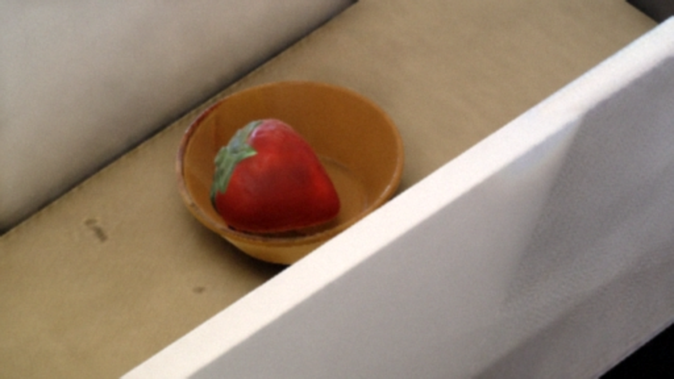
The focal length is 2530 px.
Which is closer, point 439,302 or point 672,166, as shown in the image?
point 439,302

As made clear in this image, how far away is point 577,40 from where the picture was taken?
93.5cm

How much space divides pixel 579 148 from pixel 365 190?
103 mm

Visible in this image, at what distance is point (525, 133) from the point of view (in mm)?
794

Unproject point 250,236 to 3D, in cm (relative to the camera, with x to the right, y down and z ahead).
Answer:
(-2.9, 1.6, 84.2)

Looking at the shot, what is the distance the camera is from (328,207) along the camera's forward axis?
0.867 meters

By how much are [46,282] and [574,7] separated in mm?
226

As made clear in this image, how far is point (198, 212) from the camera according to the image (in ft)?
2.795

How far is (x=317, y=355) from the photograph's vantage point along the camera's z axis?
2.537 ft

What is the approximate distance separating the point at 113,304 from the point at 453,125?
14.2cm

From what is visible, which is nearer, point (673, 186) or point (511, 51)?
point (673, 186)

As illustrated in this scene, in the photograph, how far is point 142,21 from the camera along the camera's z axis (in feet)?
2.903

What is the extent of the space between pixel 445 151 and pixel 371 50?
0.060 meters

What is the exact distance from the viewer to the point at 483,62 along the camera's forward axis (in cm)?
93.2

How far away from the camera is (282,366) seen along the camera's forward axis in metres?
0.763

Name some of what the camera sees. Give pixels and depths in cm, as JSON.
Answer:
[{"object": "red strawberry", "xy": [250, 178], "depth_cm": 84.9}]

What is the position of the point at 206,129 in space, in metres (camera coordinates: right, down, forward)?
(-0.046, -0.021, 0.886)
